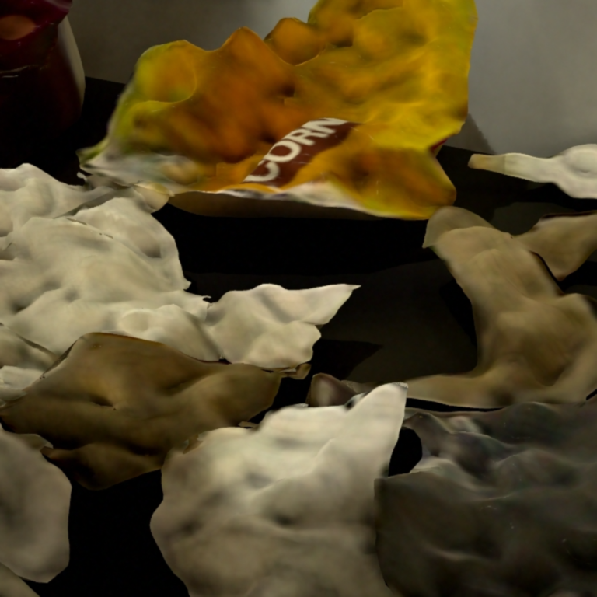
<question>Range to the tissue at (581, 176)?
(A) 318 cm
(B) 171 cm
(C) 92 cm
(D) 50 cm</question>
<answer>(D)</answer>
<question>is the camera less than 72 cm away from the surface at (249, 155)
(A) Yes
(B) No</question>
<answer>(A)</answer>
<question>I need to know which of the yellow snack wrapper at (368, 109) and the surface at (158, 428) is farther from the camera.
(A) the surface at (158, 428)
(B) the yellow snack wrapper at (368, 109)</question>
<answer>(B)</answer>
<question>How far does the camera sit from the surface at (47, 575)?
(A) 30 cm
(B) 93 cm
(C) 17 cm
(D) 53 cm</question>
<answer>(A)</answer>
